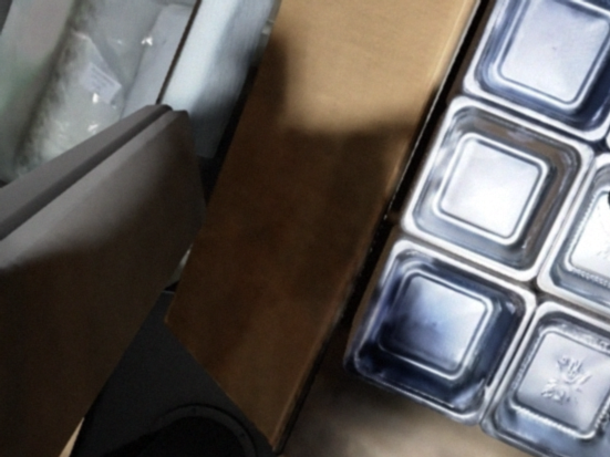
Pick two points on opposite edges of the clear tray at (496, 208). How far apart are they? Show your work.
Real size ≈ 9.8 cm
Edge pixels: (535, 286), (592, 152)
Apparent size = √((592 − 535)² + (286 − 152)²) = 146 px
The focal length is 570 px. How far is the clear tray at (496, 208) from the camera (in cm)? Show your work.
Depth = focal length × real size / apparent size = 570 × 9.8 / 146 = 38.3 cm
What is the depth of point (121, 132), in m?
0.080
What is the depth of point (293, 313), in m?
0.285
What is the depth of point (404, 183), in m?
0.533
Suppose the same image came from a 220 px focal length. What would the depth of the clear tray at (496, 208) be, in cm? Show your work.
Depth = focal length × real size / apparent size = 220 × 9.8 / 146 = 14.8 cm
